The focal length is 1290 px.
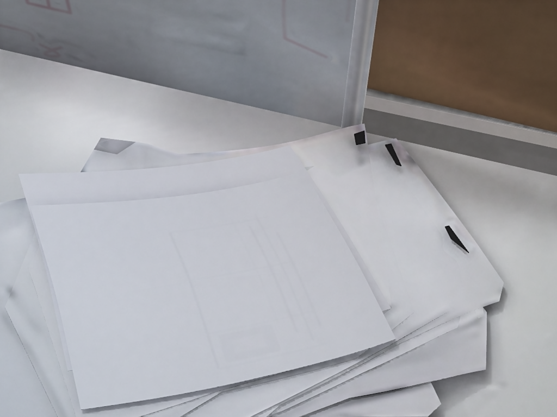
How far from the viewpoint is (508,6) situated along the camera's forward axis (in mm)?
979

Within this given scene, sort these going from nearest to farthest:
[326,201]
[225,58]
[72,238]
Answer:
[72,238]
[326,201]
[225,58]

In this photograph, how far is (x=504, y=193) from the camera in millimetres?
1022

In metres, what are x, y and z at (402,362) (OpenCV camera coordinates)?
(0.084, 0.106, 0.881)

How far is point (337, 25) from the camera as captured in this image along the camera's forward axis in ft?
3.20

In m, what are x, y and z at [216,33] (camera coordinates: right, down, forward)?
(-0.049, -0.138, 1.018)

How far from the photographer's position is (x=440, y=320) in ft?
3.02

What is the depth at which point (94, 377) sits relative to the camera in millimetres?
821

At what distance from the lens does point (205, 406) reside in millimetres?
819

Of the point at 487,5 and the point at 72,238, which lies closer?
the point at 72,238

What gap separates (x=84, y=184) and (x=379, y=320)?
22.8 cm

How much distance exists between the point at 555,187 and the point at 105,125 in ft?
1.20

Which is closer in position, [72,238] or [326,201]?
[72,238]

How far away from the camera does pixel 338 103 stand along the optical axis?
1040 millimetres

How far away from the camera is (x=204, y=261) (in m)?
0.89

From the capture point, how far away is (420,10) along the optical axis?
1.00m

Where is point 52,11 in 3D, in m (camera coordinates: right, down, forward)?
(-0.184, -0.161, 1.050)

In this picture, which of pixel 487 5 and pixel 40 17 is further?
pixel 40 17

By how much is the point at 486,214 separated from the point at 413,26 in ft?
0.52

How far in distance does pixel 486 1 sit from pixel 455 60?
67mm

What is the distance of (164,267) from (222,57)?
22.9 centimetres

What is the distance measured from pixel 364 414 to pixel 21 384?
0.22 meters

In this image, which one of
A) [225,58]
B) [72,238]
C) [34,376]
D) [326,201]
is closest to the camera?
[34,376]
